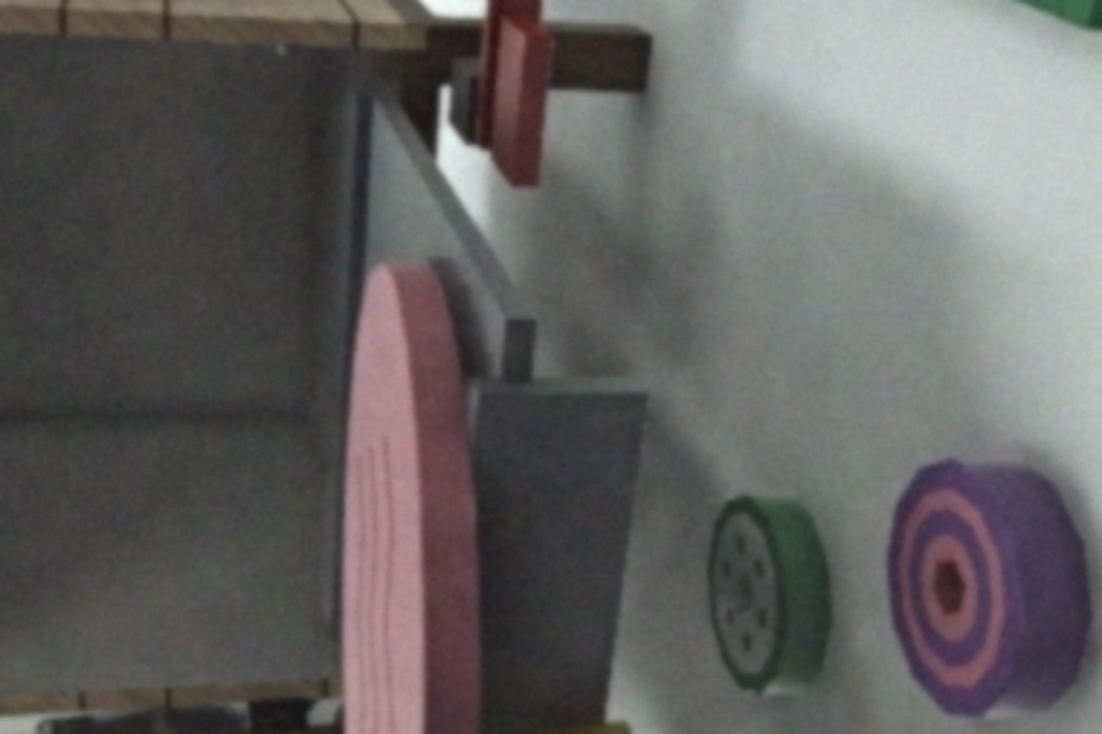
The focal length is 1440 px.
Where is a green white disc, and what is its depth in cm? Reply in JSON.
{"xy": [793, 570], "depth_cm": 25.1}
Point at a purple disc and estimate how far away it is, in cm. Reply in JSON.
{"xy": [996, 532], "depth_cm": 18.4}
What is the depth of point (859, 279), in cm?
24.2
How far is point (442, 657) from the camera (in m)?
0.199
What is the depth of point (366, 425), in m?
0.278
